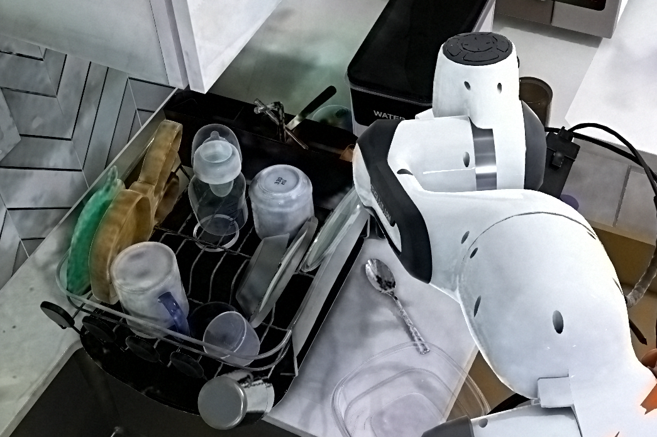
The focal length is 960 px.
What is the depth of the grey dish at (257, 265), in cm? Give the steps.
Real size ≈ 10.2 cm
Edges: (242, 309), (277, 235)
Size in pixels = √((277 − 242)² + (309 − 235)²) = 82 px
Distance = focal length × real size / size in pixels = 960 × 10.2 / 82 = 119.4 cm
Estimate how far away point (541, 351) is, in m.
0.592
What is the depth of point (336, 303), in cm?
130.2
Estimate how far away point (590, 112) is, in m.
1.510
